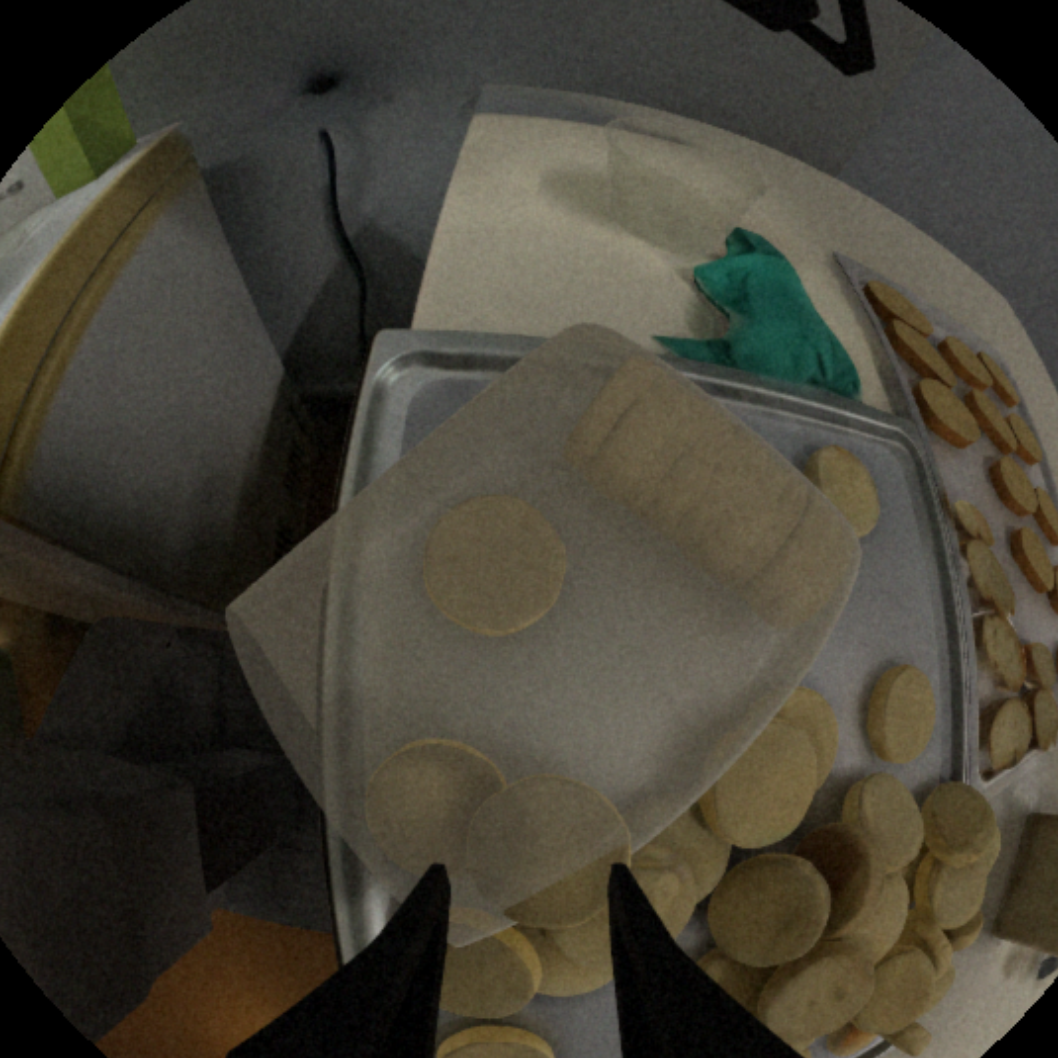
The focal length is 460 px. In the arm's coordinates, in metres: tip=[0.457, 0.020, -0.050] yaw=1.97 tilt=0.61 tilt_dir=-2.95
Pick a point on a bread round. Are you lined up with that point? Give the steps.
Bread round: pixel (592, 886)
Going straight down, the gripper lands at: (521, 857)
Error right in the image ≈ 0.022 m
Error up in the image ≈ -0.012 m
Image right, in the arm's axes = (cos(yaw), sin(yaw)) = (cos(1.97), sin(1.97)) = (-0.389, 0.921)
Image up, in the arm's axes = (-sin(yaw), cos(yaw)) = (-0.921, -0.389)
Move = error right × image right + error up × image up = 0.022 × (-0.389, 0.921) + (-0.012) × (-0.921, -0.389) = (0.002, 0.025) m
New position = tip + move = (0.457, 0.020) + (0.002, 0.025) = (0.459, 0.045) m
Length of the move = √(0.002² + 0.025²) = 0.025 m
Lined up (within 0.02 m)? 0.025 ≥ 0.02, so no
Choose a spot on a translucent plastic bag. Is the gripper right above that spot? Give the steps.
Translucent plastic bag: pixel (651, 560)
Going straight down, the gripper lands at: (521, 857)
Error right in the image ≈ 0.037 m
Error up in the image ≈ 0.087 m
Image right, in the arm's axes = (cos(yaw), sin(yaw)) = (cos(1.97), sin(1.97)) = (-0.389, 0.921)
Image up, in the arm's axes = (-sin(yaw), cos(yaw)) = (-0.921, -0.389)
Move = error right × image right + error up × image up = 0.037 × (-0.389, 0.921) + 0.087 × (-0.921, -0.389) = (-0.095, 0.000) m
New position = tip + move = (0.457, 0.020) + (-0.095, 0.000) = (0.362, 0.020) m
Length of the move = √((-0.095)² + 0.000²) = 0.095 m
Lined up (within 0.02 m)? 0.095 ≥ 0.02, so no
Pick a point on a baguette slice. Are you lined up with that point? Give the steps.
Baguette slice: pixel (1007, 724)
Going straight down, the gripper lands at: (521, 857)
Error right in the image ≈ 0.332 m
Error up in the image ≈ -0.009 m (measured parallel to the ground, though from here the point appears above the landing spot)
Image right, in the arm's axes = (cos(yaw), sin(yaw)) = (cos(1.97), sin(1.97)) = (-0.389, 0.921)
Image up, in the arm's axes = (-sin(yaw), cos(yaw)) = (-0.921, -0.389)
Move = error right × image right + error up × image up = 0.332 × (-0.389, 0.921) + (-0.009) × (-0.921, -0.389) = (-0.121, 0.309) m
New position = tip + move = (0.457, 0.020) + (-0.121, 0.309) = (0.336, 0.329) m
Length of the move = √((-0.121)² + 0.309²) = 0.332 m
Lined up (within 0.02 m)? 0.332 ≥ 0.02, so no
